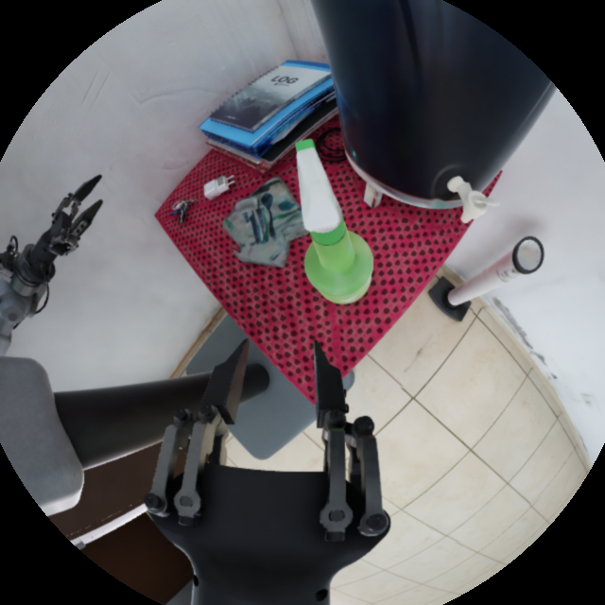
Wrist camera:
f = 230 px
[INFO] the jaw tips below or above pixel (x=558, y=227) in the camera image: below
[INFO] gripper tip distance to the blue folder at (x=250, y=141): 36.9 cm
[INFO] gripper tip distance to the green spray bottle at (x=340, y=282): 12.1 cm
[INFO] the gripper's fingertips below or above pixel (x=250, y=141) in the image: below
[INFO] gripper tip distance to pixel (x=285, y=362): 20.0 cm
